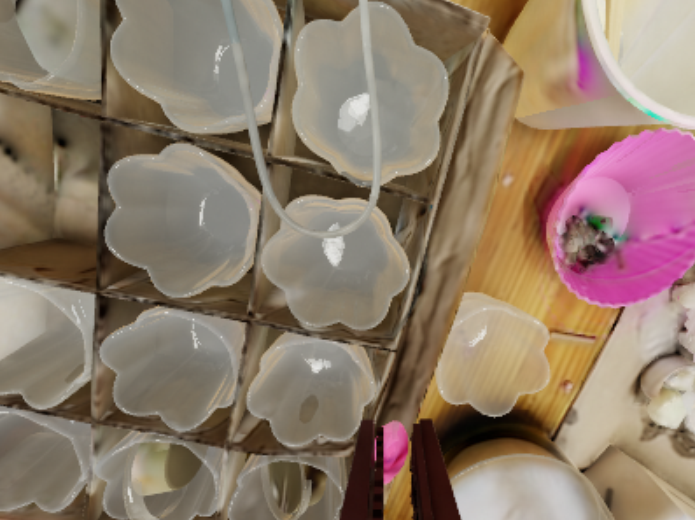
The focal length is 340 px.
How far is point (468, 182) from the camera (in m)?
0.117
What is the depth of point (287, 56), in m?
0.116
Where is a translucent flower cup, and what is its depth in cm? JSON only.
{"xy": [307, 396], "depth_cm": 17.9}
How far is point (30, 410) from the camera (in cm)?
14.0
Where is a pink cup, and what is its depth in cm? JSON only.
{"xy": [680, 214], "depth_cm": 16.4}
